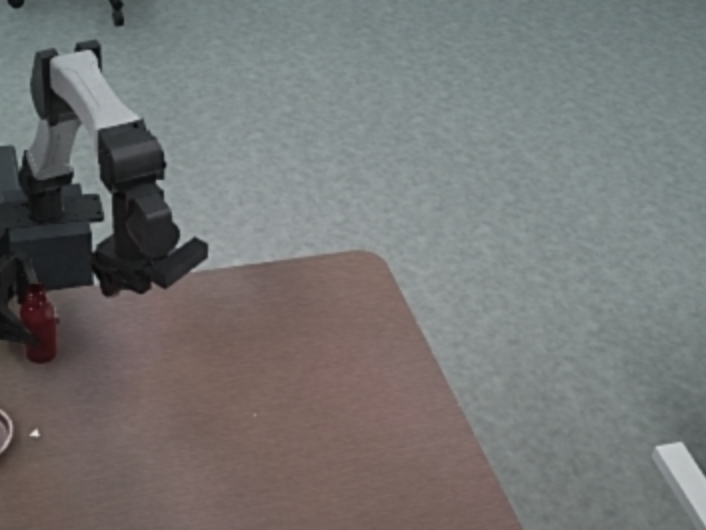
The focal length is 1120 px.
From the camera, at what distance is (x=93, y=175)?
10.449 feet

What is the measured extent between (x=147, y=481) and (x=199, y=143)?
193.0 cm

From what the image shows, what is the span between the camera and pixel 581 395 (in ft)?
9.23

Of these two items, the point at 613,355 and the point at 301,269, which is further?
the point at 613,355

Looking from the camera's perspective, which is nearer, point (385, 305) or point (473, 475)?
point (473, 475)

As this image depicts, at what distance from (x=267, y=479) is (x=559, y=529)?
111.7 centimetres

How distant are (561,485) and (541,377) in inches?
12.93

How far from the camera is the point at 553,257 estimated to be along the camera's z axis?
10.448 ft

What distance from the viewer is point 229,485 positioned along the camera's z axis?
1.57 meters

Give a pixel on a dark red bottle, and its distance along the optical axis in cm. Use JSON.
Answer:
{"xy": [47, 329], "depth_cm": 164.0}

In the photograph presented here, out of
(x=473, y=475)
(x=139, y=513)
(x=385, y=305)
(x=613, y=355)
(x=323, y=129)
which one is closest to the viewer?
(x=139, y=513)

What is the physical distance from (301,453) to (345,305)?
324 millimetres

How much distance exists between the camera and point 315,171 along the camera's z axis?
3331 mm

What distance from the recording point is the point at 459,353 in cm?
286.2

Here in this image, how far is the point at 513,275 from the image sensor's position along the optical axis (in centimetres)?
310.7

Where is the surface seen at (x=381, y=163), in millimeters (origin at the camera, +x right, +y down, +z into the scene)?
(83, -307, 3401)

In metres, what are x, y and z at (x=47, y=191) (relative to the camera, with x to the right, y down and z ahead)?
(-0.526, -0.128, 1.889)

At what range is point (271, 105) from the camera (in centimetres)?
355.0
